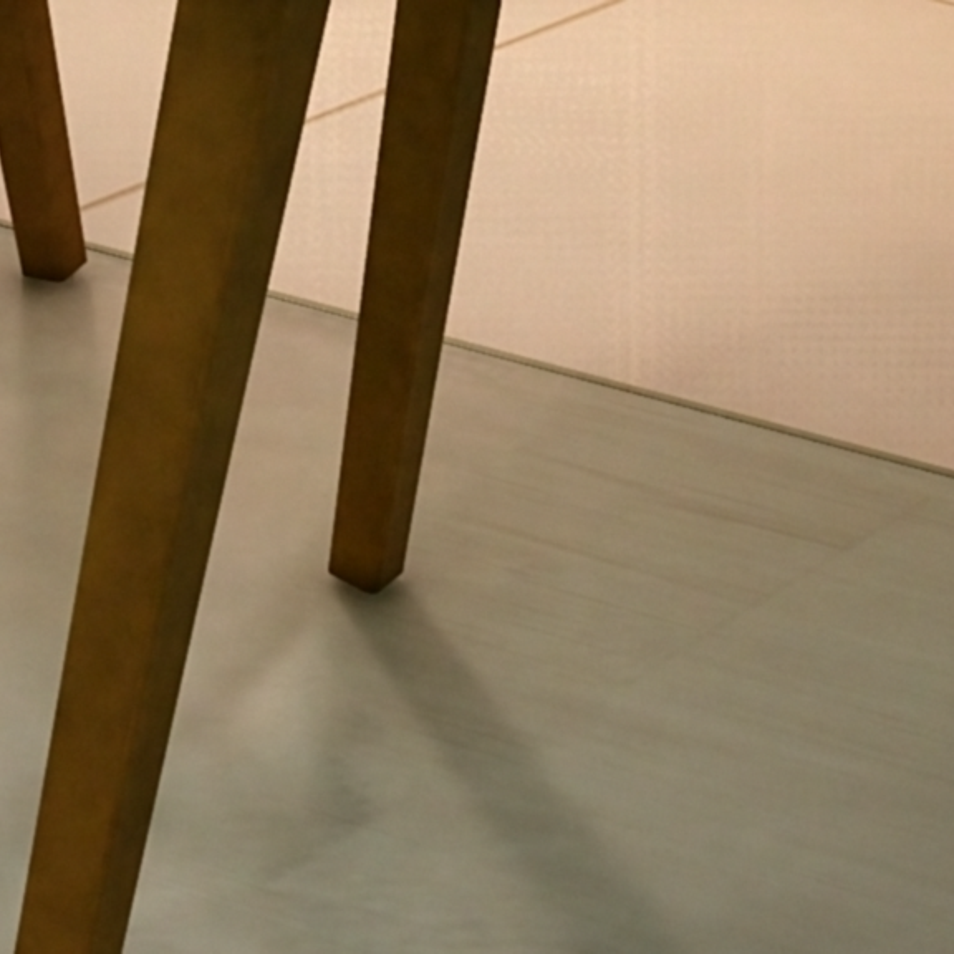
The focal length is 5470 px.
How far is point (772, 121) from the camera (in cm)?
213.2
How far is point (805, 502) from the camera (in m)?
1.710
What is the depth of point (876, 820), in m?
1.485
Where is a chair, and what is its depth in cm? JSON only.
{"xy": [153, 419], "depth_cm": 119.9}
